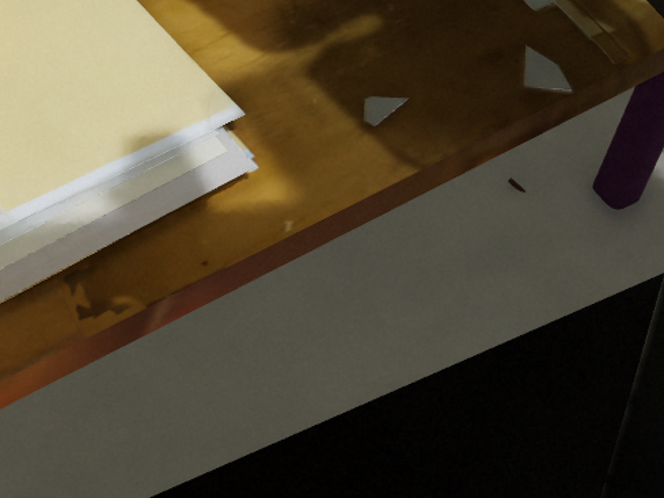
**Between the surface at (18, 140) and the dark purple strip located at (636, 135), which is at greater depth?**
dark purple strip located at (636, 135)

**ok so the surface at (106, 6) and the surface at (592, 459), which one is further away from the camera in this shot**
surface at (592, 459)

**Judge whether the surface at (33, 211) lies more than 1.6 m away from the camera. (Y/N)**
N

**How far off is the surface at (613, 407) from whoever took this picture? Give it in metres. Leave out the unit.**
1.49

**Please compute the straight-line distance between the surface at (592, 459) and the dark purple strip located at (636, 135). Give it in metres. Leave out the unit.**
0.57

